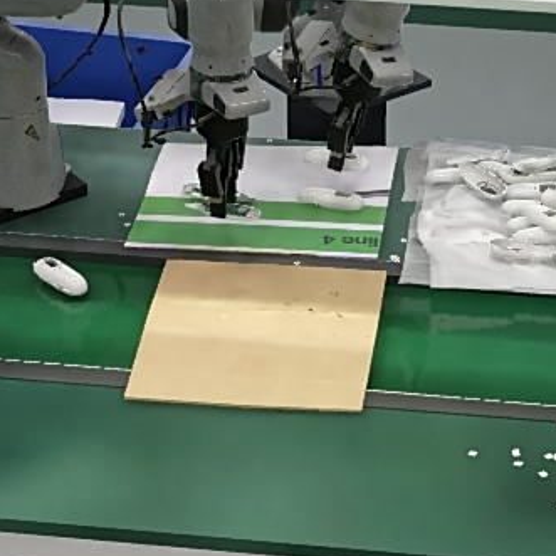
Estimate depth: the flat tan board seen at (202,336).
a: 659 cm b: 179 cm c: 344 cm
c
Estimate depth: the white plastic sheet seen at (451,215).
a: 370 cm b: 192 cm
a
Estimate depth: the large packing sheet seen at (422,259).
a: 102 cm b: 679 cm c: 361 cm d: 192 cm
c
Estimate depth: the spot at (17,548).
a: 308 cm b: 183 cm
a
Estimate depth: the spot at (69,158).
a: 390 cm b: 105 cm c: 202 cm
a
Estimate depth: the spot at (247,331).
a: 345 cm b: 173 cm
a
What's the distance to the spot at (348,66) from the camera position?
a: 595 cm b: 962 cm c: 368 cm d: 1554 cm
c
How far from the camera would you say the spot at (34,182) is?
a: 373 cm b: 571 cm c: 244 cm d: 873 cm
a
